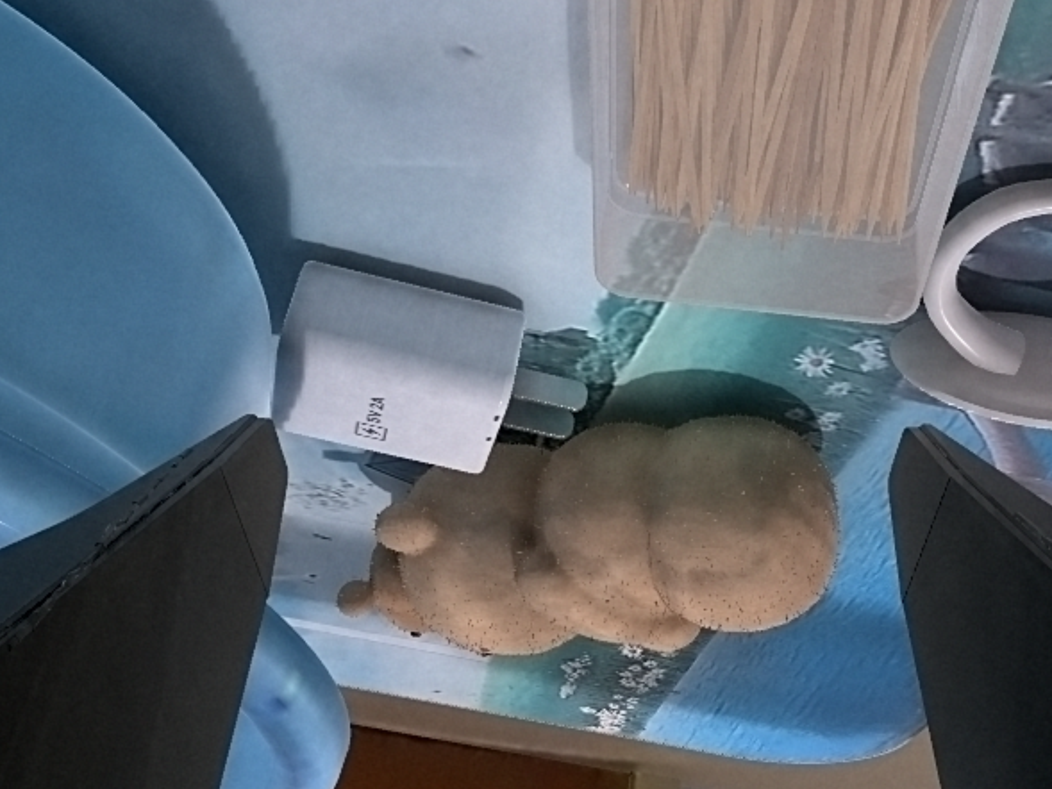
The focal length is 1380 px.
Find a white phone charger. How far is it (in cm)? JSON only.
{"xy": [447, 388], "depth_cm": 27.1}
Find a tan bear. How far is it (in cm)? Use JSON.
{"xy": [524, 547], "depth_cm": 30.6}
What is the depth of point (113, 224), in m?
0.208
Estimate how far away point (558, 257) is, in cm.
27.0
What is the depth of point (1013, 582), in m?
0.110
